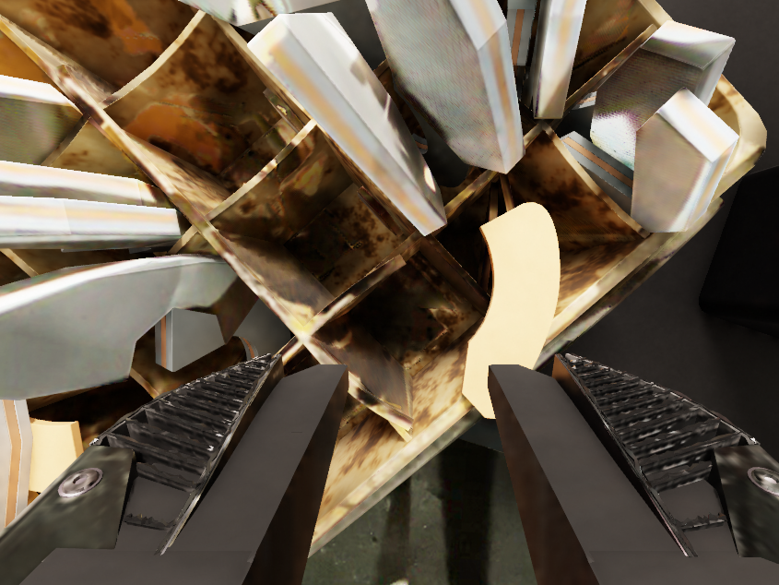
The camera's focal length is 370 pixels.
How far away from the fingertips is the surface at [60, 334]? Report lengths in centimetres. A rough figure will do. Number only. 13
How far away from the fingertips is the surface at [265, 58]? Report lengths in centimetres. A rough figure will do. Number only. 10
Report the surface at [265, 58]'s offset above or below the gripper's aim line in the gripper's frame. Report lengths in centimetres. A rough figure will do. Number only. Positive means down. -9
